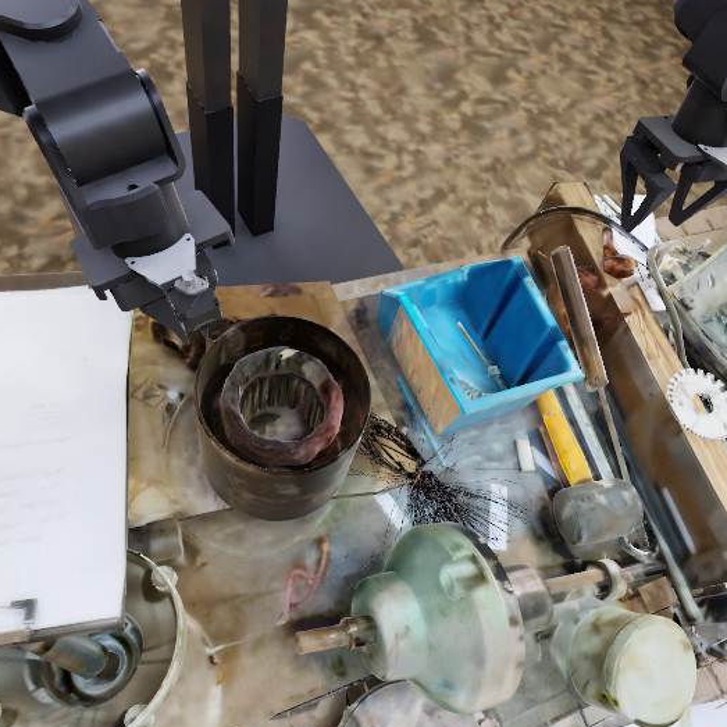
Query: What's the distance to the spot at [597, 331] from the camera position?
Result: 730 millimetres
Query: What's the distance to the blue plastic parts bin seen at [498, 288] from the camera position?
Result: 709 millimetres
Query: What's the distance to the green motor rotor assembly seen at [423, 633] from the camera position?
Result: 460 millimetres
